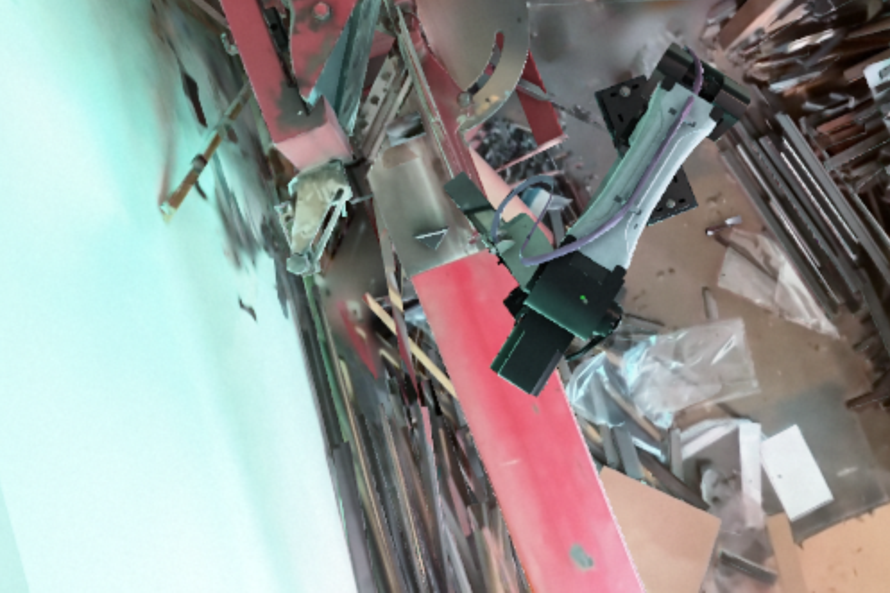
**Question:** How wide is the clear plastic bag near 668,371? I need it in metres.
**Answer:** 0.18 m.

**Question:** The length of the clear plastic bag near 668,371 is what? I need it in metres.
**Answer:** 0.30 m.

